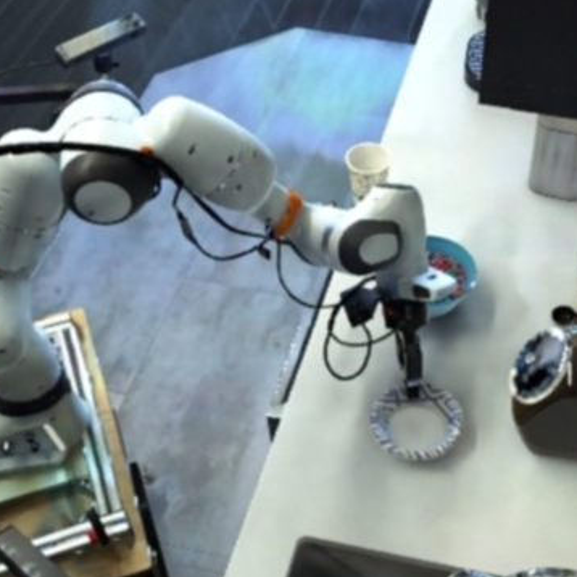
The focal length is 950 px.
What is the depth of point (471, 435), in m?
1.58
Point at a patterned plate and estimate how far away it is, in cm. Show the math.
Position in the image: (405, 435)
Edges: (369, 420), (463, 420)
Span in the image = 463 - 369 = 94 px
Physical span ~ 15.4 cm
Depth = focal length * physical span / span in the image = 950 * 15.4 / 94 = 155.6 cm
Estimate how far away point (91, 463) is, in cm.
165.0
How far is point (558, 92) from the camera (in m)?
1.12
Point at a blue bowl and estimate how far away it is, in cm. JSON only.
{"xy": [434, 310], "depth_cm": 169.5}
